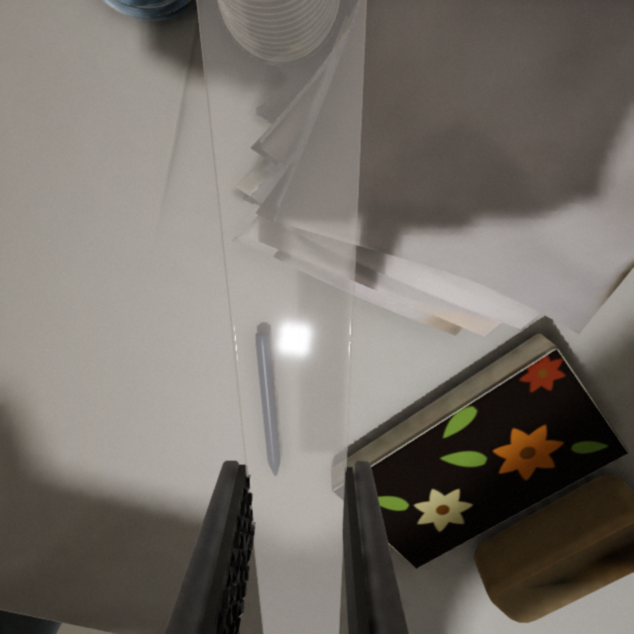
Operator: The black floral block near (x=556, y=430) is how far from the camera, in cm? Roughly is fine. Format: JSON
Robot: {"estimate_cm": 23}
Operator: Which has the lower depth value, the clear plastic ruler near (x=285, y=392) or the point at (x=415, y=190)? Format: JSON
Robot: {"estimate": "clear plastic ruler near (x=285, y=392)"}
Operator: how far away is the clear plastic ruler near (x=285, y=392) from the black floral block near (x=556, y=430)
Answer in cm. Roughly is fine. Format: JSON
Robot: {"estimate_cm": 20}
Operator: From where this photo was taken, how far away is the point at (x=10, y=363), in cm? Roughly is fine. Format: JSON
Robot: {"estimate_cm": 23}
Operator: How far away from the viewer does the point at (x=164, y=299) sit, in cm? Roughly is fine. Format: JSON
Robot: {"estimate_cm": 22}
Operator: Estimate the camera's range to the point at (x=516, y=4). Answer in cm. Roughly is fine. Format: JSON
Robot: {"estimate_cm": 10}
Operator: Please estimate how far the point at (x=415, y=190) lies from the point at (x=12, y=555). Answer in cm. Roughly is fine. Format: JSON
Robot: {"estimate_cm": 36}
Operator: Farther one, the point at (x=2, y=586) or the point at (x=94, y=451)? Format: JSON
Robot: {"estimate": "point at (x=2, y=586)"}
